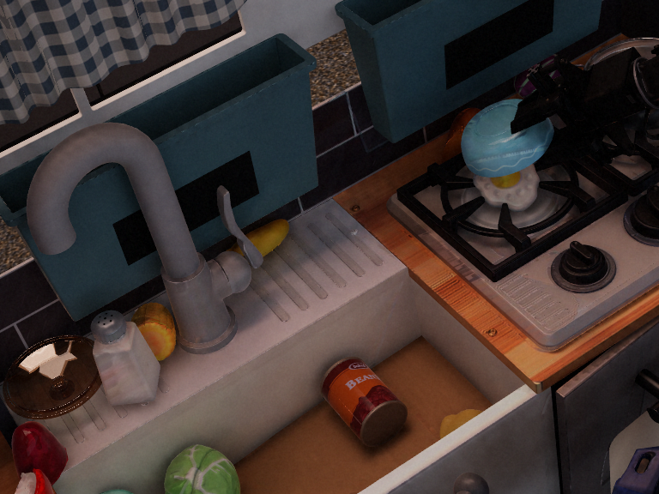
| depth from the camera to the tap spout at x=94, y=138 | 78.9 cm |
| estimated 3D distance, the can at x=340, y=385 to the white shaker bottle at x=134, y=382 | 16.3 cm |
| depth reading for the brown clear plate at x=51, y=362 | 94.3 cm |
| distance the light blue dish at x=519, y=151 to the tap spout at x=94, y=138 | 32.7 cm |
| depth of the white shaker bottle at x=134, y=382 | 89.8 cm |
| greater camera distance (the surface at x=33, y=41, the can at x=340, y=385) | the can at x=340, y=385 |
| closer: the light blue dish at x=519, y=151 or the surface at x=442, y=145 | the light blue dish at x=519, y=151 |
